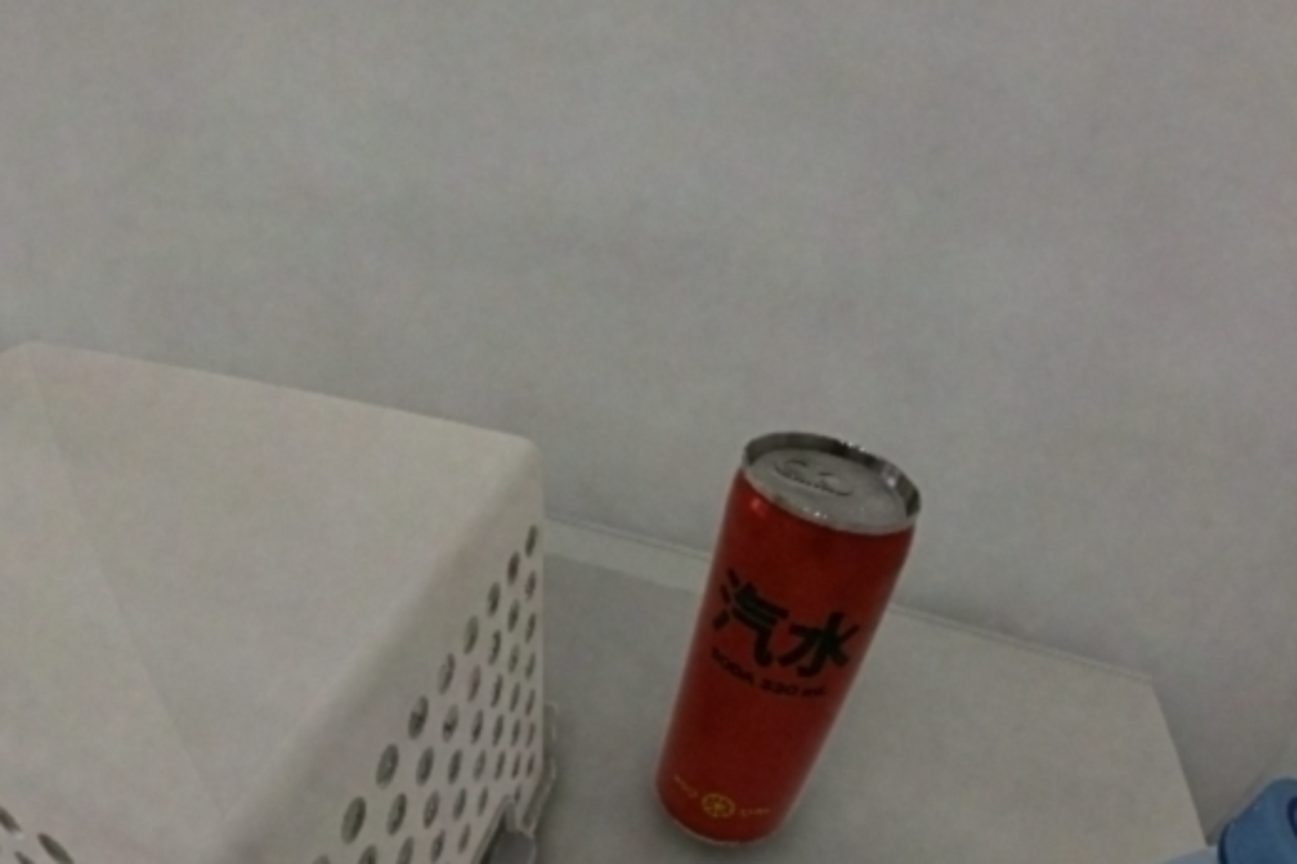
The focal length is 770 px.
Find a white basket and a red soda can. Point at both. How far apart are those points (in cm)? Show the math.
White basket: at (227, 685), depth: about 12.5 cm
Red soda can: at (812, 641), depth: about 21.0 cm
Gap in the image plane: about 12.9 cm
Depth gap = 21.0 - 12.5 = 8.5 cm
Distance = sqrt(gap in the image plane^2 + depth gap^2) = sqrt(12.9^2 + 8.5^2) = 15.4 cm
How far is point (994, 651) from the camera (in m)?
0.394
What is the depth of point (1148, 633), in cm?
36.8
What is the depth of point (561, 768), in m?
0.301
